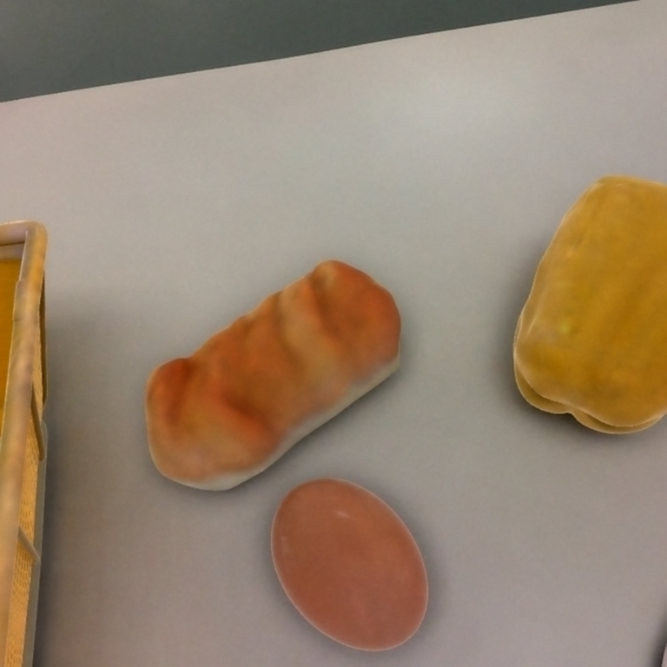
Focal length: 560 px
Please tell me the depth of the orange brown bread roll located at (325, 324) as seen from the camera. -> roughly 22 centimeters
Estimate depth: the surface at (540, 342). -> roughly 19 centimeters
The brown egg located at (363, 552) is how far from the camera? -> roughly 17 centimeters
Estimate the camera's range to the surface at (205, 456). -> roughly 20 centimeters
From where this photo was taken, how far away is the surface at (292, 270)? -> roughly 28 centimeters
